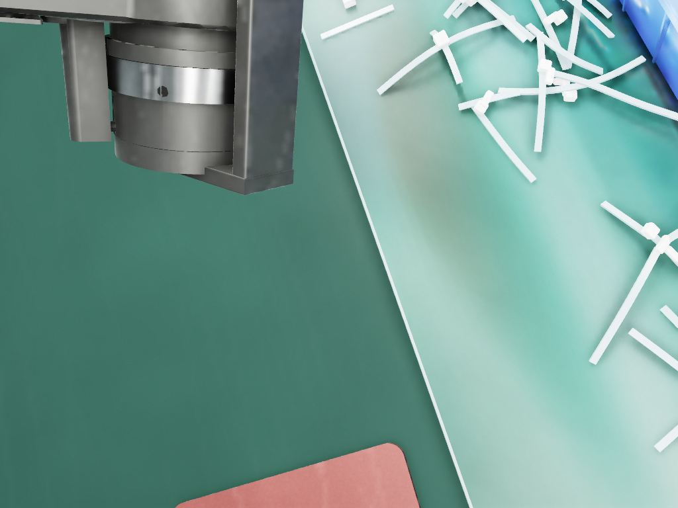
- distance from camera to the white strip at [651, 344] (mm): 407
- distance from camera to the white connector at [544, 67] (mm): 456
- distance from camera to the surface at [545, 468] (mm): 410
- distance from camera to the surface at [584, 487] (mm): 403
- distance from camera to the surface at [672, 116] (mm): 430
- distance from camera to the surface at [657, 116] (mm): 448
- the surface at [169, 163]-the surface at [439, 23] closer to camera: surface at [169, 163]
